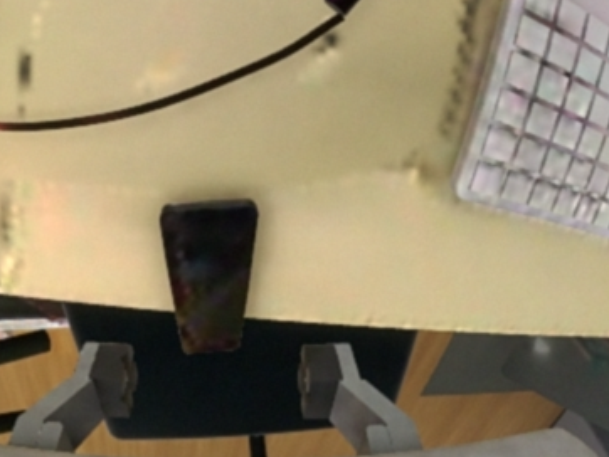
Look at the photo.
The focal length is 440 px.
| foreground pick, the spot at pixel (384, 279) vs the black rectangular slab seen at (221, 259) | The black rectangular slab seen at (221, 259) |
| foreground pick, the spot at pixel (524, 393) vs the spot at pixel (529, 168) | The spot at pixel (529, 168) |
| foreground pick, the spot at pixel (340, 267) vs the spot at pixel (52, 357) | The spot at pixel (340, 267) |
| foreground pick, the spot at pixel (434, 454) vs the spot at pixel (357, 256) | The spot at pixel (434, 454) |
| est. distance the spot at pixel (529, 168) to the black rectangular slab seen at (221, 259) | 0.152 metres |
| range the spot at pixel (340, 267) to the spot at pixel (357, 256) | 0.010 metres |
